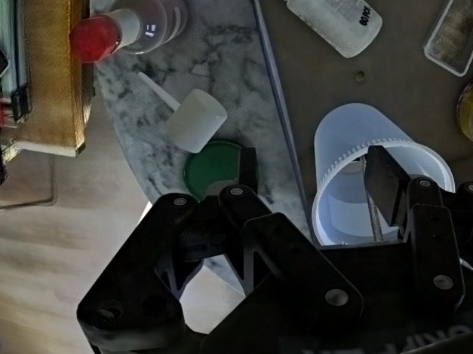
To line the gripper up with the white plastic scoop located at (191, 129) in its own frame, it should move 0.079 meters left and 0.047 meters down.
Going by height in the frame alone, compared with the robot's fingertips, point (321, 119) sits higher.
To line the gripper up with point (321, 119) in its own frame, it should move 0.052 meters right and 0.051 meters down.
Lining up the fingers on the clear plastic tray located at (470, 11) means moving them 0.213 meters right and 0.075 meters up.
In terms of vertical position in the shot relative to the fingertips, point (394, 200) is further down.
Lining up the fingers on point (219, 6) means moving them 0.052 meters left and 0.066 meters up.
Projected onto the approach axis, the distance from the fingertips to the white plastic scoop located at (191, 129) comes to 0.170 meters.
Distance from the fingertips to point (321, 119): 0.219 meters.
